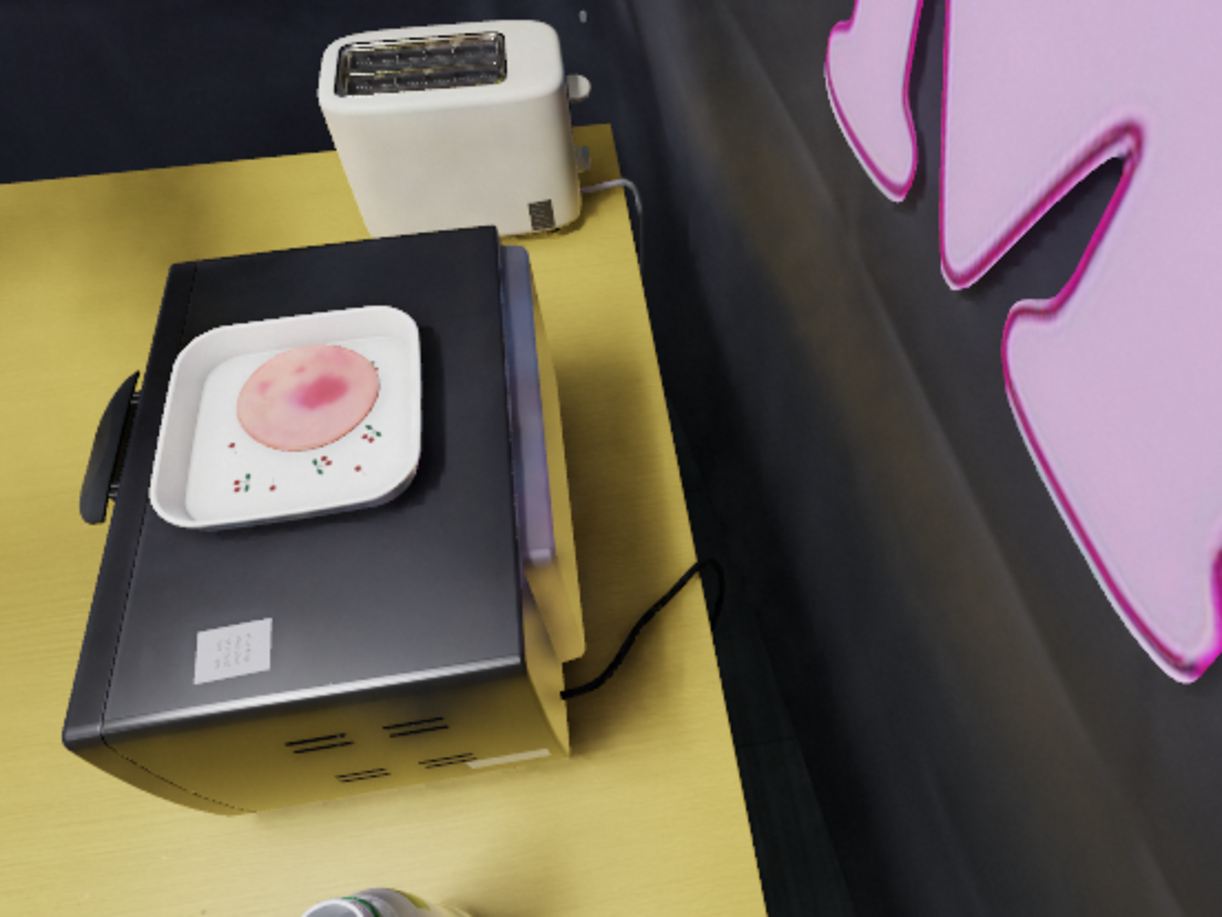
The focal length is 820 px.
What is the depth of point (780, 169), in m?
0.619
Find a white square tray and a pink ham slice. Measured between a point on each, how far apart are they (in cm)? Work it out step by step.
White square tray: at (237, 490), depth ≈ 47.0 cm
Pink ham slice: at (337, 402), depth ≈ 49.9 cm
Gap across the image ≈ 7.0 cm
Depth gap = 49.9 - 47.0 = 2.9 cm
Total distance = sqrt(gap across the image^2 + depth gap^2) = sqrt(7.0^2 + 2.9^2) = 7.6 cm
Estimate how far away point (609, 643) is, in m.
0.635
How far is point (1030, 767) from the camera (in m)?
0.447
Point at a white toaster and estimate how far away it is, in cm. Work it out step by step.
Location: (426, 167)
Edges: (328, 128), (572, 128)
Span in the image = 572 - 328 = 244 px
True span ≈ 22.0 cm
Depth = focal length * true span / span in the image = 820 * 22.0 / 244 = 73.9 cm
